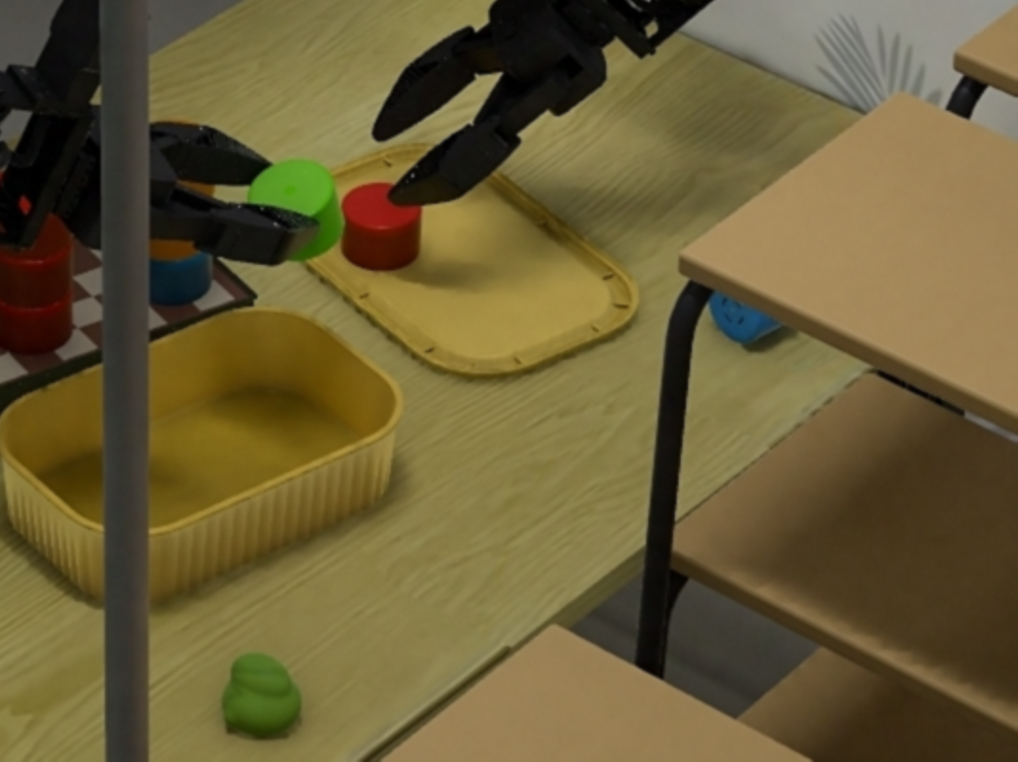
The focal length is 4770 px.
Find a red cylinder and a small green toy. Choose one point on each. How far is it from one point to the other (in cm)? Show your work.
Red cylinder: pixel (33, 294), depth ≈ 300.9 cm
Small green toy: pixel (258, 684), depth ≈ 280.0 cm
Difference in the image plane ≈ 27.4 cm
Depth difference = 300.9 - 280.0 = 20.9 cm
Distance = sqrt(difference in the image plane^2 + depth difference^2) = sqrt(27.4^2 + 20.9^2) = 34.5 cm
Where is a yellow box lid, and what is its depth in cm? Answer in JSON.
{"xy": [500, 265], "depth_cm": 319.2}
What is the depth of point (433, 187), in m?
3.10
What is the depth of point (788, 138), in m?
3.34
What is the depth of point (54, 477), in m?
3.00
